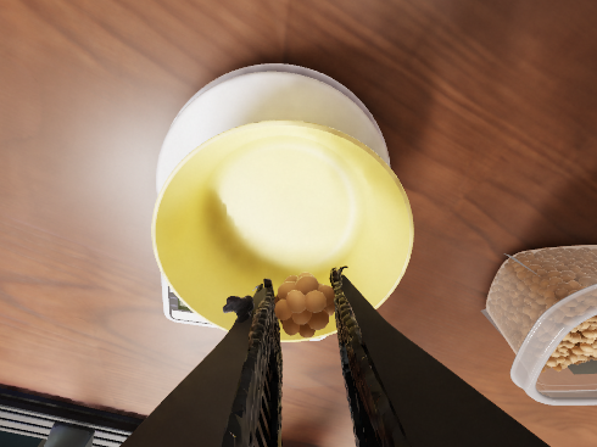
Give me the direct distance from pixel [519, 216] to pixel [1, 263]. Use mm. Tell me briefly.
Measured point to point, pixel [519, 216] and pixel [1, 263] are 437 millimetres apart.
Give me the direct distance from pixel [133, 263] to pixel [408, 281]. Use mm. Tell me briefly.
Measured point to point, pixel [133, 263] and pixel [408, 281] are 248 millimetres apart.
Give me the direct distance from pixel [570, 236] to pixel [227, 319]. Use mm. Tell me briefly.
Measured point to point, pixel [570, 236] and pixel [227, 319] are 286 millimetres apart.
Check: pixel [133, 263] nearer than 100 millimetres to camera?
No.
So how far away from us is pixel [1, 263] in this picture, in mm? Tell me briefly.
From the viewpoint of this photo, pixel [1, 263] is 216 millimetres away.
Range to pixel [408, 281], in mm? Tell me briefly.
Seen from the camera, pixel [408, 281] lies at a depth of 246 millimetres.
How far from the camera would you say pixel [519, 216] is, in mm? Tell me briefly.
From where the picture was taken, pixel [519, 216] is about 218 millimetres away.
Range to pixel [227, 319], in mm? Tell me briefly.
From where the picture was taken, pixel [227, 319] is about 146 millimetres away.
